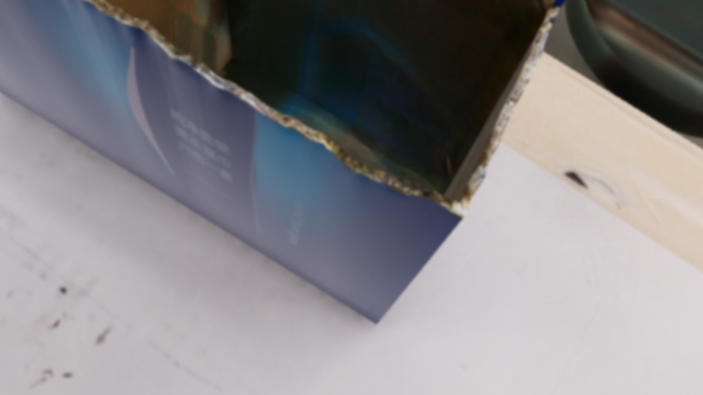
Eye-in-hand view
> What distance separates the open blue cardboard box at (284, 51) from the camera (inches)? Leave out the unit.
14.7
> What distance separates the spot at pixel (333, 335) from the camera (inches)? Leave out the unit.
14.1
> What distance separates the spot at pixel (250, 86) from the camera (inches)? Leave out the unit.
15.8
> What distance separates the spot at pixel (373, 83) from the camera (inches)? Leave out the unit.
13.9
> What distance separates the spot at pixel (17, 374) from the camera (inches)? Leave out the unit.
13.3
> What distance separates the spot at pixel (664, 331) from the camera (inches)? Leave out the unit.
14.8
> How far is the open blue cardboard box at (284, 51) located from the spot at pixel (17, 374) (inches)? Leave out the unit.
8.1
